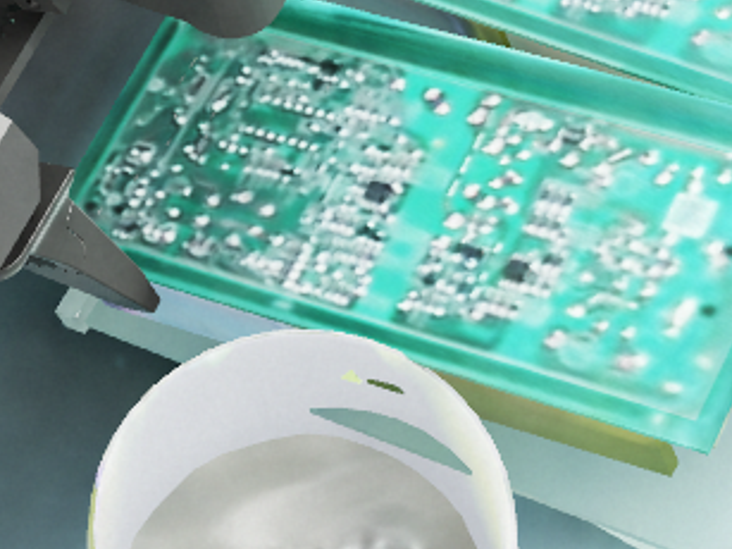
**Question:** Find the distance between the spot at (191, 428) and the camera.
**Answer:** About 77.5 cm.

**Question:** Kindly provide the distance between the spot at (704, 433) and the spot at (675, 483).
**Answer:** About 4.7 cm.

**Question:** camera to the spot at (375, 457) distance pls
**Answer:** About 80.0 cm.

**Question:** Guess how far the spot at (404, 457) is from the lens.
**Answer:** About 79.7 cm.

**Question:** How far off is the spot at (704, 433) from whoever took this picture?
**Answer:** About 70.2 cm.

**Question:** Need depth of the spot at (17, 192) from the camera.
**Answer:** About 69.5 cm.

**Question:** how far away is the spot at (191, 404) from the camera in this shot
**Answer:** About 75.9 cm.

**Question:** How far is the spot at (17, 192) away from the spot at (191, 404)?
**Answer:** About 8.7 cm.

